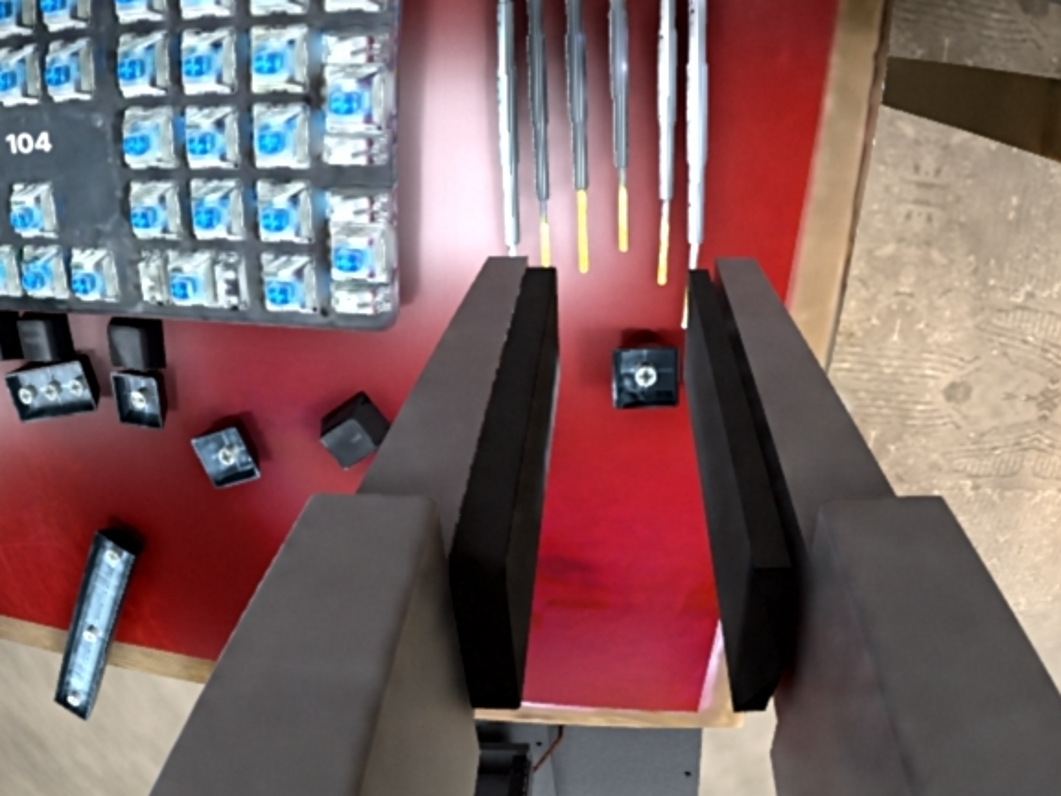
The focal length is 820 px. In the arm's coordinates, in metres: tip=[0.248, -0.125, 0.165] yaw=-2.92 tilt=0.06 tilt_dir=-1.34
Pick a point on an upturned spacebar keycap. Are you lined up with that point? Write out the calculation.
Upturned spacebar keycap: at (91, 638)
Where the gripper would land: (617, 142)
Offset right in the picture ≈ -0.206 m
Offset up in the picture ≈ -0.175 m
Picture right, in the arm's axes = (cos(yaw), sin(yaw)) = (cos(-2.92), sin(-2.92)) = (-0.976, -0.220)
Picture up, in the arm's axes = (-sin(yaw), cos(yaw)) = (0.220, -0.976)
Move = offset right × picture right + offset up × picture up = -0.206 × (-0.976, -0.220) + (-0.175) × (0.220, -0.976) = (0.163, 0.216) m
Goal = tip + move = (0.248, -0.125) + (0.163, 0.216) = (0.411, 0.091) m
Distance to move = √(0.163² + 0.216²) = 0.271 m
Lined up (within 0.02 m)? 0.271 ≥ 0.02, so no
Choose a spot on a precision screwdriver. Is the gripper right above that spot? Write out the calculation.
Precision screwdriver: at (693, 94)
Where the gripper would land: (617, 142)
Offset right in the picture ≈ 0.018 m
Offset up in the picture ≈ 0.013 m
Picture right, in the arm's axes = (cos(yaw), sin(yaw)) = (cos(-2.92), sin(-2.92)) = (-0.976, -0.220)
Picture up, in the arm's axes = (-sin(yaw), cos(yaw)) = (0.220, -0.976)
Move = offset right × picture right + offset up × picture up = 0.018 × (-0.976, -0.220) + 0.013 × (0.220, -0.976) = (-0.015, -0.017) m
Goal = tip + move = (0.248, -0.125) + (-0.015, -0.017) = (0.233, -0.142) m
Distance to move = √((-0.015)² + (-0.017)²) = 0.023 m
Lined up (within 0.02 m)? 0.023 ≥ 0.02, so no
